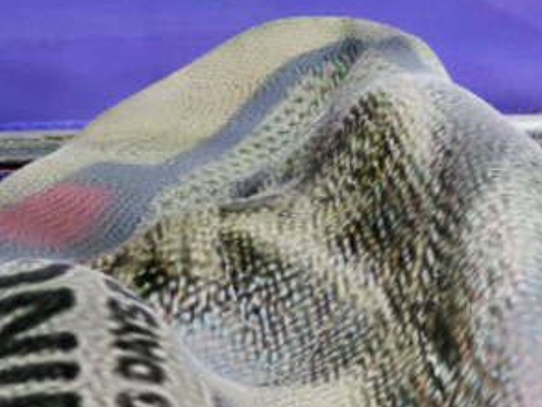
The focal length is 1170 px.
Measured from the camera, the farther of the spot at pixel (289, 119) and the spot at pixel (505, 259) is the spot at pixel (289, 119).
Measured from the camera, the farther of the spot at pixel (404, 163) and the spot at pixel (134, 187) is the spot at pixel (134, 187).
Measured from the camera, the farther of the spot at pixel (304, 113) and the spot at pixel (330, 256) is the spot at pixel (304, 113).
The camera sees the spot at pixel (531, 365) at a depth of 0.088 metres.
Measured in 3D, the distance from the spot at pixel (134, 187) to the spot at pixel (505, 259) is 0.113 metres.
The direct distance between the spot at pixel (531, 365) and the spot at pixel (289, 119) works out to 0.162 metres.
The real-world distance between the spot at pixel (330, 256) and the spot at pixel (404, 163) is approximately 0.013 metres.
